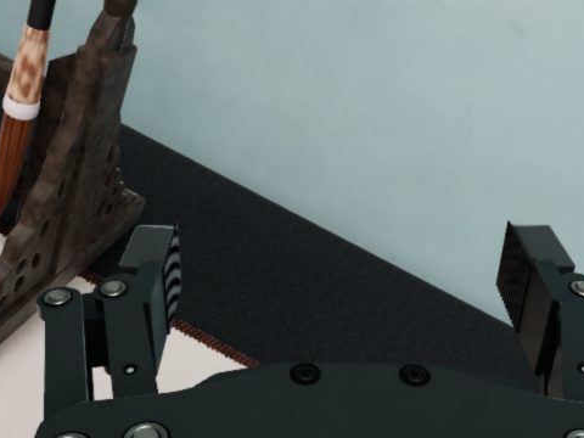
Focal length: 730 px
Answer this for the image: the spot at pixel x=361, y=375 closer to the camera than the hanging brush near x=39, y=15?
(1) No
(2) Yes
2
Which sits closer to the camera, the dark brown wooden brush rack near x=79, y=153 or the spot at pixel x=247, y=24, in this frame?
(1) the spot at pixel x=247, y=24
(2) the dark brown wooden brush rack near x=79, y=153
2
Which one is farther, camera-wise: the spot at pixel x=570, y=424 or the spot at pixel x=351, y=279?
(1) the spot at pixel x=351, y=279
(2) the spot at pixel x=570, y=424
1
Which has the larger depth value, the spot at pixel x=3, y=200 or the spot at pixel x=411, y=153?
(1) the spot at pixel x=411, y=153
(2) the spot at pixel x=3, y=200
1
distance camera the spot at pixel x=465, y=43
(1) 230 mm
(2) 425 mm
2
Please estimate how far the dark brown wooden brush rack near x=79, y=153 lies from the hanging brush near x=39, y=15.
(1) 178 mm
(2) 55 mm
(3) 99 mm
2
